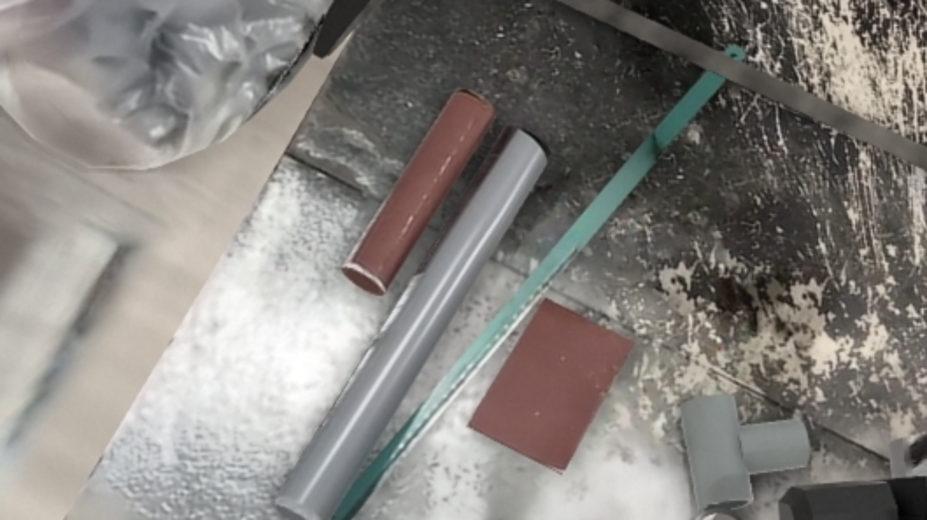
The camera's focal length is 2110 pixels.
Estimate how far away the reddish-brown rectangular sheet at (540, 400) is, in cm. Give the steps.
Physical size ~ 7.0 cm
Edge pixels: (514, 449), (586, 318)
Size in pixels = sqrt((586 - 514)**2 + (449 - 318)**2) = 149 px
Depth = focal length * physical size / size in pixels = 2110 * 7.0 / 149 = 99.1 cm
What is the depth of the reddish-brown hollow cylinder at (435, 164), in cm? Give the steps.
Physical size ~ 10.3 cm
Edge pixels: (359, 286), (480, 94)
Size in pixels = sqrt((480 - 359)**2 + (286 - 94)**2) = 227 px
Depth = focal length * physical size / size in pixels = 2110 * 10.3 / 227 = 95.7 cm
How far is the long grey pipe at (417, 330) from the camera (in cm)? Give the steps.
Physical size ~ 2.5 cm
Edge pixels: (389, 313), (437, 342)
Size in pixels = sqrt((437 - 389)**2 + (342 - 313)**2) = 56 px
Depth = focal length * physical size / size in pixels = 2110 * 2.5 / 56 = 94.2 cm
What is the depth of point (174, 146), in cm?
113.1
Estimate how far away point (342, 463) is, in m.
0.90
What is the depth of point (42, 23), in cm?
111.6
